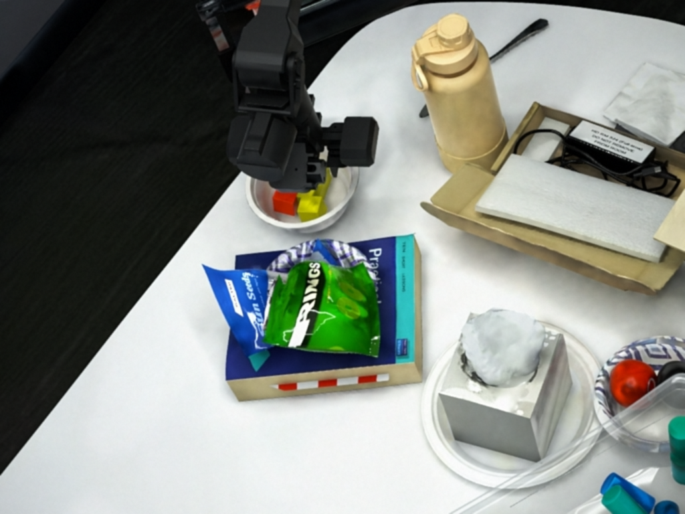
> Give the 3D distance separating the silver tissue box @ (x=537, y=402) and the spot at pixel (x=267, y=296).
~0.38 m.
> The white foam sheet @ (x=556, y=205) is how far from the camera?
~1.96 m.
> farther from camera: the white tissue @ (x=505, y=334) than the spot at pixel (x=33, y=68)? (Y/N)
N.
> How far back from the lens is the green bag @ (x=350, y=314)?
~1.89 m.
